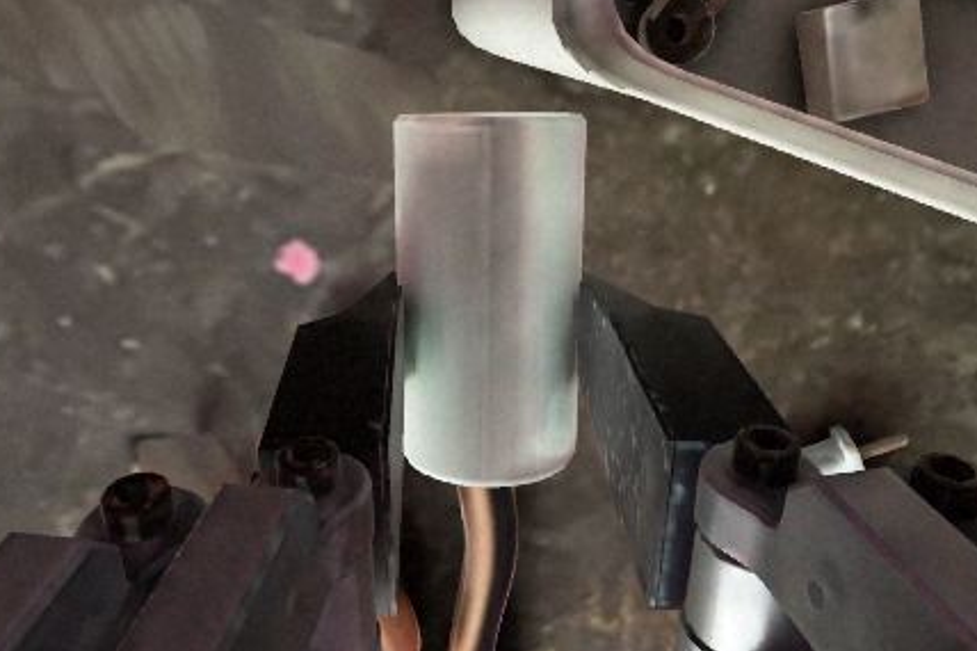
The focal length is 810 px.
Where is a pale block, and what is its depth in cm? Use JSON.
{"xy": [852, 49], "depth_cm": 21.3}
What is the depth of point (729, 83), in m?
0.238
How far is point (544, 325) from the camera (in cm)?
11.2
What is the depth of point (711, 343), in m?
0.091
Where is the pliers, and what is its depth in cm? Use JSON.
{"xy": [478, 606], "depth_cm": 26.2}
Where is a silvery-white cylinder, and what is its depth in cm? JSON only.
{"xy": [487, 368], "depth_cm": 11.1}
